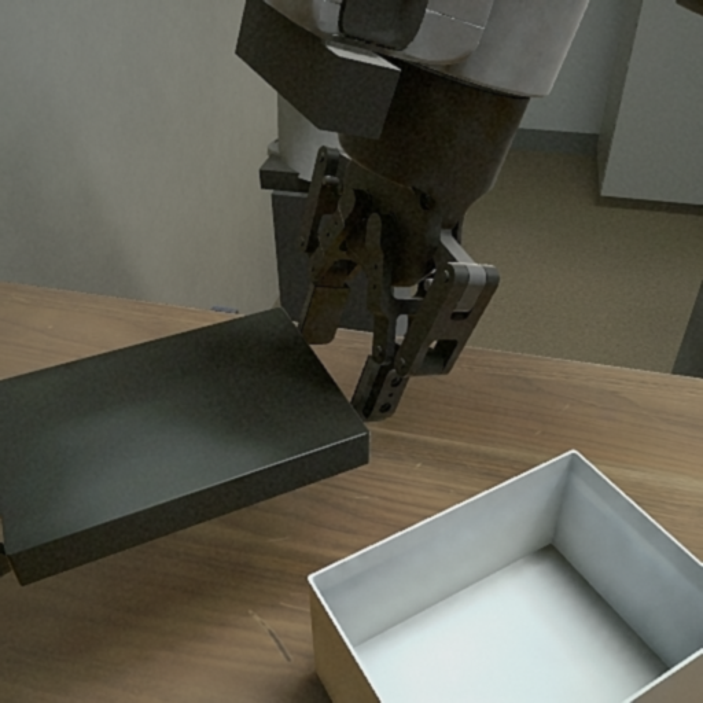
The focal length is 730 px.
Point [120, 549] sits 311 millimeters from the camera.
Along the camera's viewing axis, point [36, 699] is 361 millimeters out.
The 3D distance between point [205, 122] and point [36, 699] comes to 1405 millimeters.
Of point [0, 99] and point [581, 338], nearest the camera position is point [0, 99].
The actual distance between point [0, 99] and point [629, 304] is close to 1775 millimeters.
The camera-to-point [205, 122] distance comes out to 1586 millimeters.
